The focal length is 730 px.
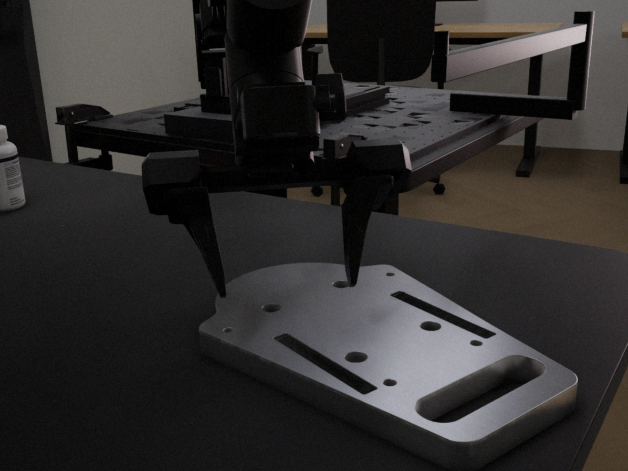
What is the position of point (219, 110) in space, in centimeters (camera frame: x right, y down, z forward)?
(-13.9, -18.5, 106.8)

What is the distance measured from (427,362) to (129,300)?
11.02 inches

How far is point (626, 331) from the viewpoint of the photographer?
1.807ft

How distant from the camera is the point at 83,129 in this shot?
1177 millimetres

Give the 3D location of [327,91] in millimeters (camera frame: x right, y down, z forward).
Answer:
(9, -92, 463)

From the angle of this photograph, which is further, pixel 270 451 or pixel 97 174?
pixel 97 174

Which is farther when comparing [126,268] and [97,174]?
[97,174]

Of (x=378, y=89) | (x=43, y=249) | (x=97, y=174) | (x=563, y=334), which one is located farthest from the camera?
(x=378, y=89)

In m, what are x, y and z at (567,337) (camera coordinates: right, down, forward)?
(0.189, 0.076, 0.543)

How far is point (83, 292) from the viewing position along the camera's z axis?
0.647m

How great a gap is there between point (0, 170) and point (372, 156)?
0.551 metres

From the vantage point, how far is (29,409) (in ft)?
1.536

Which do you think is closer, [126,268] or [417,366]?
[417,366]

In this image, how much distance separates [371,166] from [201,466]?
22.7 centimetres

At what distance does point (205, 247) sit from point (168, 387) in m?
0.098

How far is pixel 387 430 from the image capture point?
424mm

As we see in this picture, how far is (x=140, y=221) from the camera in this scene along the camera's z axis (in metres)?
0.838

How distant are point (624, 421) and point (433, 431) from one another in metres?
1.496

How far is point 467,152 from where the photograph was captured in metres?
1.041

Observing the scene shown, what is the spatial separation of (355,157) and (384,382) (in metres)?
0.164

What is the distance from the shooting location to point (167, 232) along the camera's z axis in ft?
2.617

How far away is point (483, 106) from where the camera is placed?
118.8 cm

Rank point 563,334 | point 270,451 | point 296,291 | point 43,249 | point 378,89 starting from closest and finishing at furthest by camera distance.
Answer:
point 270,451, point 563,334, point 296,291, point 43,249, point 378,89
